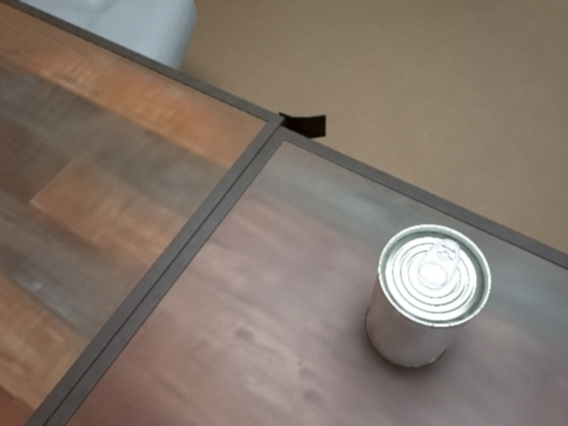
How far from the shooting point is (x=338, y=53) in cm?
147.8

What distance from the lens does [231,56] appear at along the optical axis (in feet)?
4.936

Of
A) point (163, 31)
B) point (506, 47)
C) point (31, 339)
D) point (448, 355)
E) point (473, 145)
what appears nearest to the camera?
point (448, 355)

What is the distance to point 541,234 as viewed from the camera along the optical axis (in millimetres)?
1137

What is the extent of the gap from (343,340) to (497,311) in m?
0.100

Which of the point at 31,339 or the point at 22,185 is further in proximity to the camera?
the point at 22,185

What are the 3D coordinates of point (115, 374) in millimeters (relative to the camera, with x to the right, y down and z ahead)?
(-107, 103, 311)

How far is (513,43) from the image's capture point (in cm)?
144.8

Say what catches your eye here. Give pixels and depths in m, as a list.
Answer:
- silver can (422, 284): 0.236 m

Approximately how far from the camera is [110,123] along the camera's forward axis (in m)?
0.417

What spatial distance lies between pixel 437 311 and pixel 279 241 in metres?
0.144

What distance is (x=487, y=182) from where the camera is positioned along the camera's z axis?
1.217 metres

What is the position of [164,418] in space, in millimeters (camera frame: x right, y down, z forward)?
(-72, 124, 296)

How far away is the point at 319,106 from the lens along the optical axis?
1.378 metres

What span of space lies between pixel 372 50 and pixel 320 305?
4.265 feet

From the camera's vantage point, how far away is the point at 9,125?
0.424 metres

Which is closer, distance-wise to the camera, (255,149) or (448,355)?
(448,355)

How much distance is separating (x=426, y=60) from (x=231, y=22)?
63.1cm
